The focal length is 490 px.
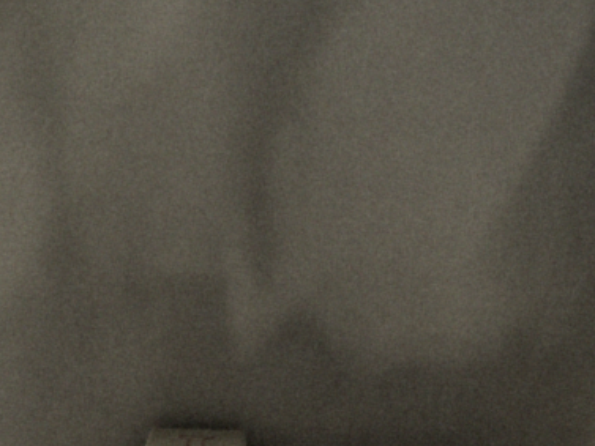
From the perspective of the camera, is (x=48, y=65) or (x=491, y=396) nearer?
(x=48, y=65)

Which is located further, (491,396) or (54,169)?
(491,396)

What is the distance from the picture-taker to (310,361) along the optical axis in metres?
0.150

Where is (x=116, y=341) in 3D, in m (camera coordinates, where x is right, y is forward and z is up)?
(-0.055, 0.142, -0.037)

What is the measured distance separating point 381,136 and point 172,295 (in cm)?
8.1

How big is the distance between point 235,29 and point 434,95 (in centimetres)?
6.7

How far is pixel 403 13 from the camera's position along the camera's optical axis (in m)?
0.151

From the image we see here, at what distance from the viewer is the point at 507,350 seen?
16.0 centimetres

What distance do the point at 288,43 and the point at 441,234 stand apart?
77mm

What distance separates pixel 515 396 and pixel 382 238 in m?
0.080

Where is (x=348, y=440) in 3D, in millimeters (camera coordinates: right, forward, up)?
(18, 153, -72)

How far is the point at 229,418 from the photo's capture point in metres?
0.147

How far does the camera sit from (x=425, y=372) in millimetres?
156

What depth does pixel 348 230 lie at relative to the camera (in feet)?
0.493

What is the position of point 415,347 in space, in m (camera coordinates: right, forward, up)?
(0.039, 0.155, -0.040)

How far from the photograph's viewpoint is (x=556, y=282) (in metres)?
0.162

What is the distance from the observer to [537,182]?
0.522ft

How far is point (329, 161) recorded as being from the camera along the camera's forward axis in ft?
0.488

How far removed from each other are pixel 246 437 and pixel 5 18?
161 millimetres

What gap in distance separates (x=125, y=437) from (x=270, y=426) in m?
0.048
